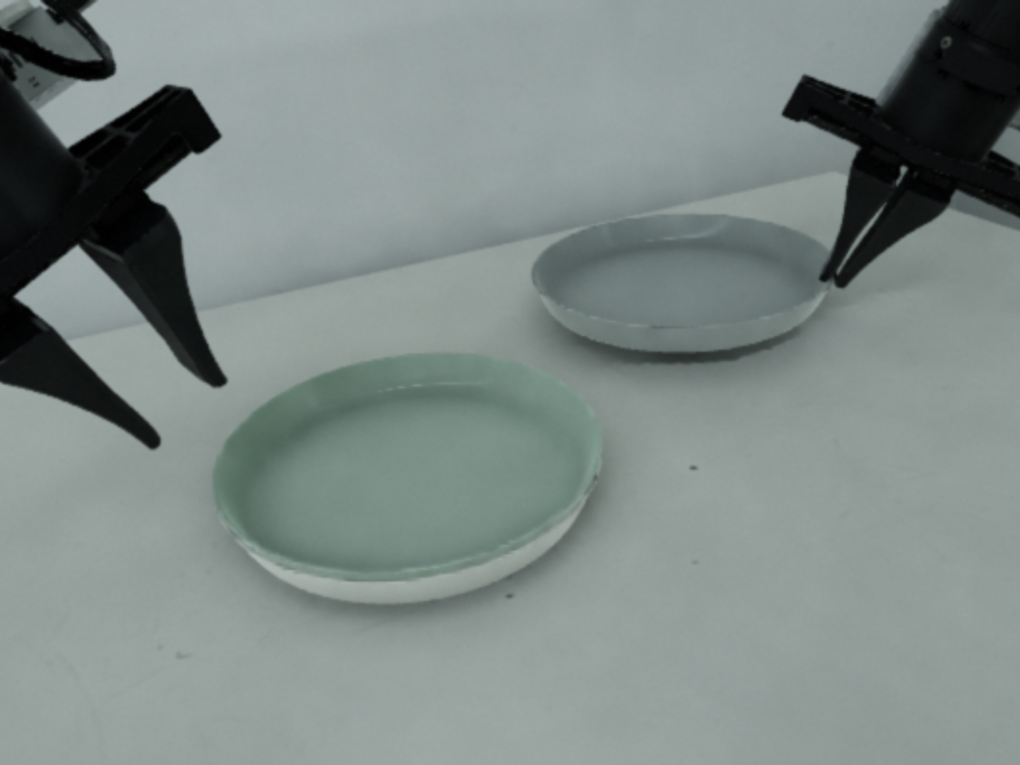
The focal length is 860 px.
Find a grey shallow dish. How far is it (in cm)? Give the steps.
Location: (646, 277)
Edges: (533, 283), (832, 283)
Apparent size = 832 - 533 = 299 px
Physical size ≈ 18.1 cm
Distance = focal length × physical size / apparent size = 860 × 18.1 / 299 = 52.1 cm
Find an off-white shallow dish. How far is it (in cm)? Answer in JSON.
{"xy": [410, 586], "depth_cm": 33.6}
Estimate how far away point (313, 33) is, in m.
0.584
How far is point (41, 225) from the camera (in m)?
0.250
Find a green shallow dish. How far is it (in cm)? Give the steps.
Location: (404, 437)
Edges: (212, 498), (602, 434)
Apparent size = √((602 - 212)² + (498 - 434)²) = 395 px
Physical size ≈ 18.5 cm
Distance = focal length × physical size / apparent size = 860 × 18.5 / 395 = 40.3 cm
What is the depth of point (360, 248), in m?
0.667
